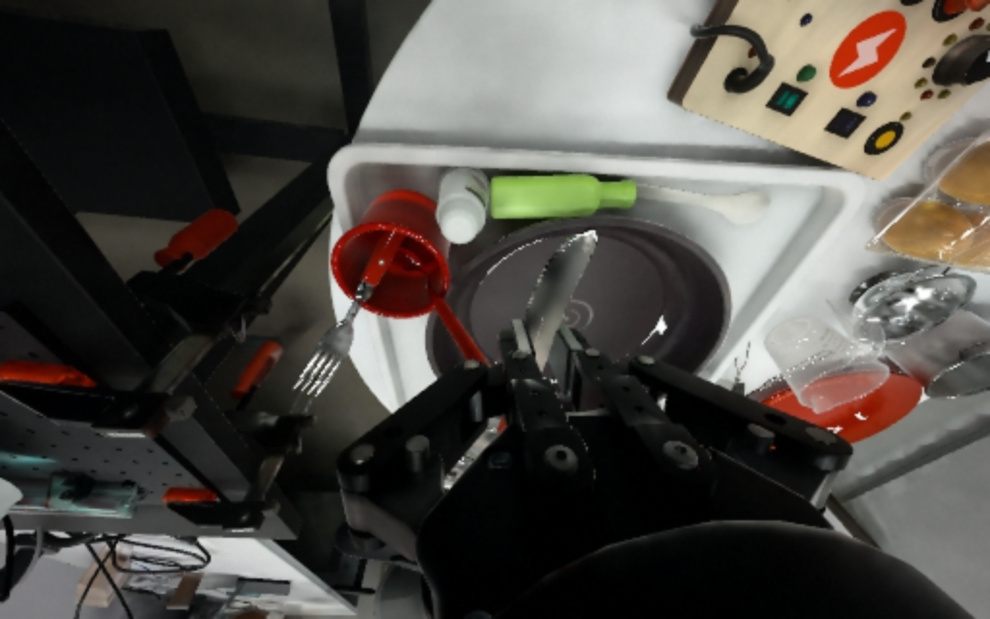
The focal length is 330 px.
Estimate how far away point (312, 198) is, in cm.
57.8
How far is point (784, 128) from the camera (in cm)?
24.6
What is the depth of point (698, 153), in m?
0.285
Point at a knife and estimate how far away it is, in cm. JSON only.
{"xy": [538, 320], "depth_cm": 15.0}
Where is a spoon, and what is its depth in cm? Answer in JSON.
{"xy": [749, 209], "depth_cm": 31.0}
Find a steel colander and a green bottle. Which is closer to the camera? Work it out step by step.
Steel colander: pixel (894, 302), depth ≈ 38.6 cm
Green bottle: pixel (528, 190), depth ≈ 25.8 cm
Comparison: 25.8 < 38.6
Answer: green bottle
